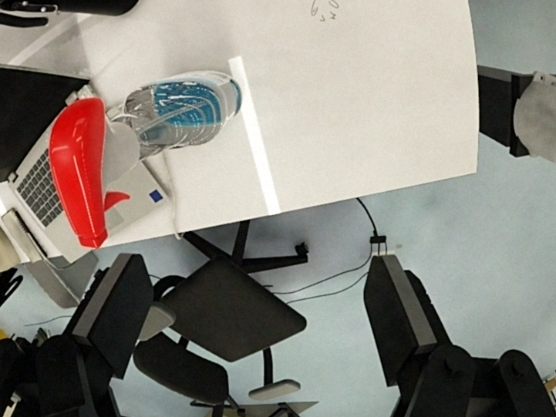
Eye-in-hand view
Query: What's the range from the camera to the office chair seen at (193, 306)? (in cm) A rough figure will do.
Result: Approx. 99 cm
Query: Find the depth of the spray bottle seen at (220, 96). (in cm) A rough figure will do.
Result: Approx. 25 cm
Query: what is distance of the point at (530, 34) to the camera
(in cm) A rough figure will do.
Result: Approx. 83 cm
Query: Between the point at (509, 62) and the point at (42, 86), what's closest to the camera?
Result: The point at (42, 86)
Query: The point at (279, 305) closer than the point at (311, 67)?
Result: No
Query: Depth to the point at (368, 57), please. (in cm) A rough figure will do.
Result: Approx. 33 cm
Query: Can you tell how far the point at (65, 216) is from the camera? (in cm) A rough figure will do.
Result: Approx. 44 cm
